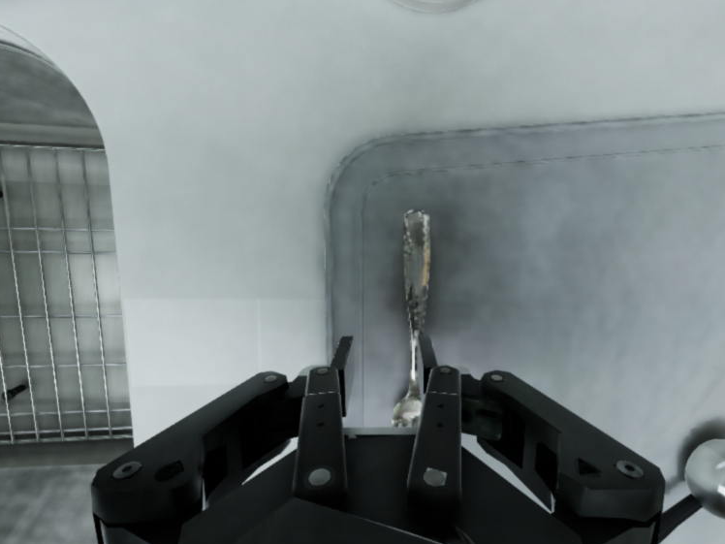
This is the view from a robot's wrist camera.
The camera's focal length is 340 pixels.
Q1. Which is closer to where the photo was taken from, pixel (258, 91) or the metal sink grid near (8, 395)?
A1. pixel (258, 91)

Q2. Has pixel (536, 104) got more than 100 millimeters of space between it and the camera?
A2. yes

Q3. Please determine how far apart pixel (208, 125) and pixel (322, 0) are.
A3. They're about 91 millimeters apart.

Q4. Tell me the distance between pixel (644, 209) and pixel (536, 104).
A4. About 100 millimeters, straight-line.

